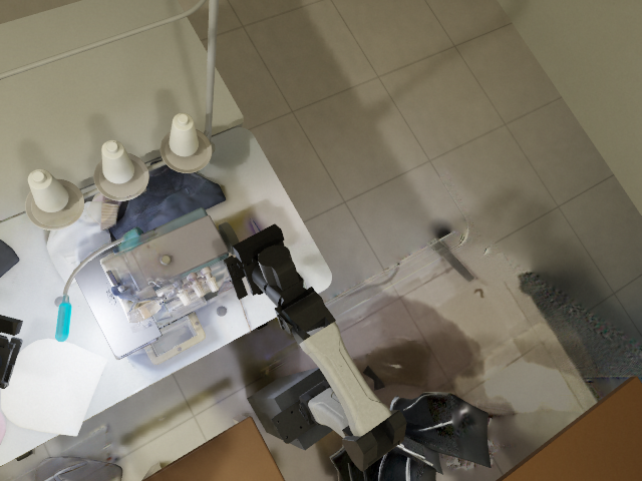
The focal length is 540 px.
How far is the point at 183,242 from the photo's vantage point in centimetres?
112.4

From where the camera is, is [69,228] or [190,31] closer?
[69,228]

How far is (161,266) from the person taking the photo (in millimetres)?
1100

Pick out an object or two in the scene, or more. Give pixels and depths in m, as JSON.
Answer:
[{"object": "white fabric", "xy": [63, 372], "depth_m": 1.200}, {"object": "beige striped block", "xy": [106, 222], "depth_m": 1.276}, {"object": "teal rounded tube", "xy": [62, 329], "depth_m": 1.004}]

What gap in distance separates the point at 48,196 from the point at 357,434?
30.18 inches

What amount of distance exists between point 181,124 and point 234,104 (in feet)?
1.120

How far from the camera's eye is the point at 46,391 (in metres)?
1.182

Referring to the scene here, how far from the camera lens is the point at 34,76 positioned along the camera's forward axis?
137.5cm

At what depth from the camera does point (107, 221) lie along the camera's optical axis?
1.276m

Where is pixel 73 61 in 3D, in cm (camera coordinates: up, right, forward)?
(46.6, -64.3, 140.9)

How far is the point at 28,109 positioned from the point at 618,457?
1.734 metres

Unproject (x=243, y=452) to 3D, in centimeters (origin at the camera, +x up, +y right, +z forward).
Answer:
(-59.4, -21.8, 151.6)

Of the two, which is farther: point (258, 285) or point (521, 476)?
point (521, 476)

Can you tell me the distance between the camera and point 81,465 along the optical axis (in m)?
1.779

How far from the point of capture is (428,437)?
1421 mm

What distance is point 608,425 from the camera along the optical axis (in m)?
1.409

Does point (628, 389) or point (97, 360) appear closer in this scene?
point (97, 360)

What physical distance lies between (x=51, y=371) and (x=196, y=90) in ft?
2.580
